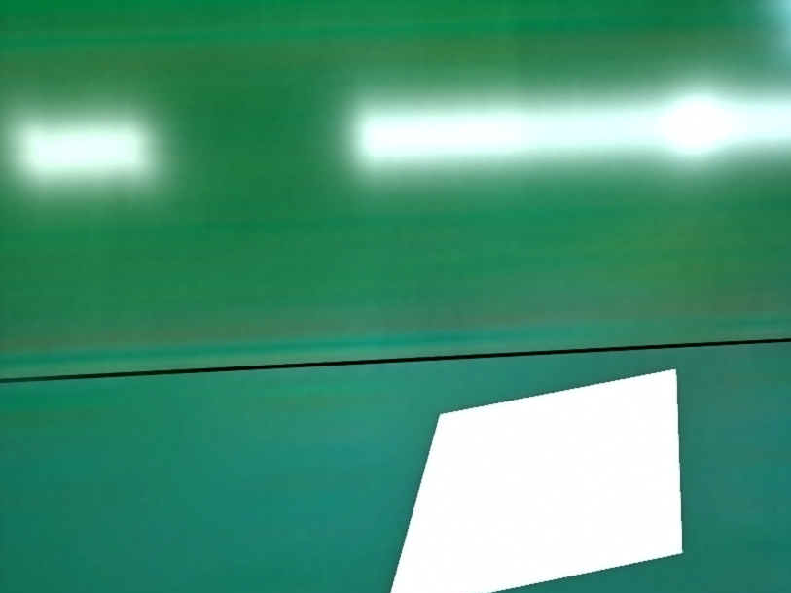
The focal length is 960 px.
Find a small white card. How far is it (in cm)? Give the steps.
Position in the image: (577, 515)
Endpoints: (412, 514), (678, 461)
Apparent size = √((678 - 412)² + (514 - 461)²) = 271 px
Real size ≈ 4.8 cm
Depth = focal length · real size / apparent size = 960 · 4.8 / 271 = 17.0 cm
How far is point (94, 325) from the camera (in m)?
0.176
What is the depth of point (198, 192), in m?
0.183
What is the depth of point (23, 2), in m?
0.191
